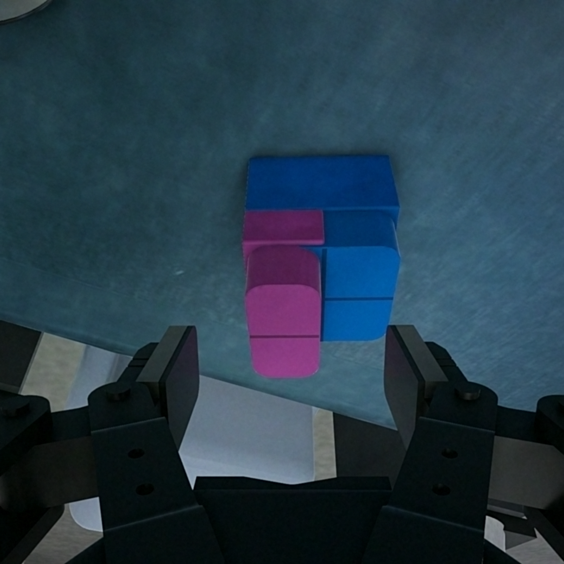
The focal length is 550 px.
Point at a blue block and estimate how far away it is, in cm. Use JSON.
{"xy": [372, 248], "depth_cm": 20.6}
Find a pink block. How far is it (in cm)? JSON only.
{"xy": [287, 325], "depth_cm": 21.0}
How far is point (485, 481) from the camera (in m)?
0.08
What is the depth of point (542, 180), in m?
0.25
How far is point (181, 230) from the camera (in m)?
0.28
